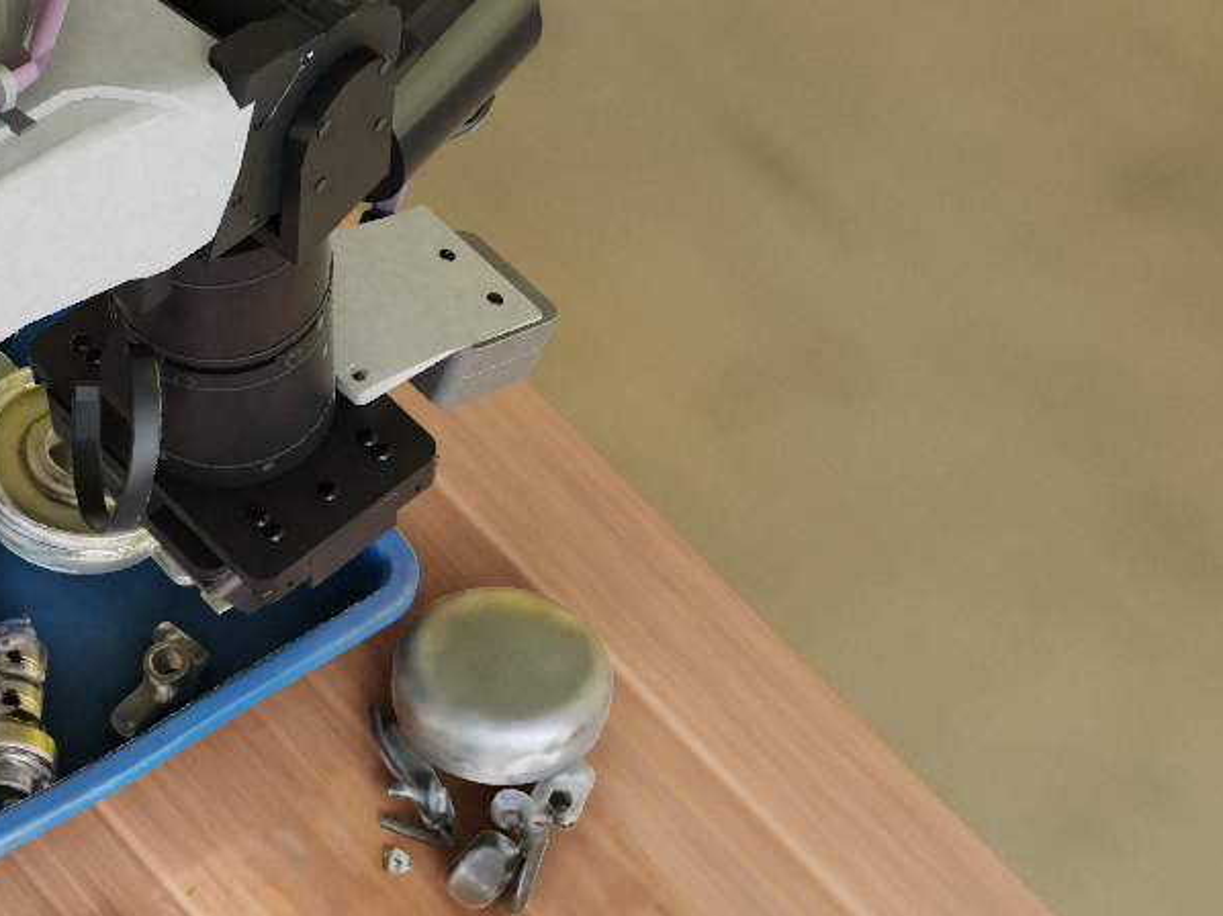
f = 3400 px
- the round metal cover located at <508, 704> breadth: 3 inches
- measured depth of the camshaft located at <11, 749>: 39 inches
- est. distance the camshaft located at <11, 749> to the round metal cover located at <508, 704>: 6 inches
